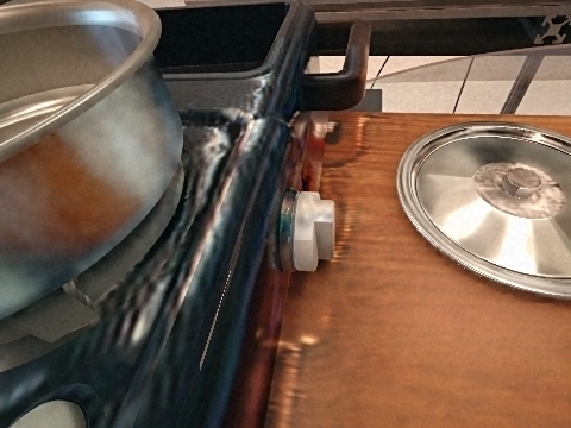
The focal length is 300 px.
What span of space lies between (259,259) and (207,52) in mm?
199

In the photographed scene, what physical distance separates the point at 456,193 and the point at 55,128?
134mm

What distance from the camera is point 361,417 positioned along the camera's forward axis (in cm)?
8.2

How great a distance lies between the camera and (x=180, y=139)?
0.08m

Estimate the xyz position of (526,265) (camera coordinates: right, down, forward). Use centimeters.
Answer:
(8.7, 1.9, 10.2)

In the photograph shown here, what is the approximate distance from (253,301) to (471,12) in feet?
0.93

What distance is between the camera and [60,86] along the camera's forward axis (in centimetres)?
10.6

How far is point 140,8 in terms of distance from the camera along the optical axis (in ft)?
0.24

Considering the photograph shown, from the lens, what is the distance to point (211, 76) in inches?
5.13

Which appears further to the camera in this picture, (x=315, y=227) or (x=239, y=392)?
(x=315, y=227)

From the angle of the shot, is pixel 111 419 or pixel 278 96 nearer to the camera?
pixel 111 419

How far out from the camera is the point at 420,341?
92 millimetres

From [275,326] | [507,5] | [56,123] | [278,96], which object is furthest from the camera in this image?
[507,5]

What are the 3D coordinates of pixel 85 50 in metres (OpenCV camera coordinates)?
(-0.063, -0.052, 0.097)

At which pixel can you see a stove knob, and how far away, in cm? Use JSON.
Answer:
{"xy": [313, 211], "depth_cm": 9.2}

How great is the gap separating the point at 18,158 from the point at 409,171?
133 mm

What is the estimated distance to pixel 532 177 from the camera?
0.12 metres

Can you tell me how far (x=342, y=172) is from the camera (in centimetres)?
14.5
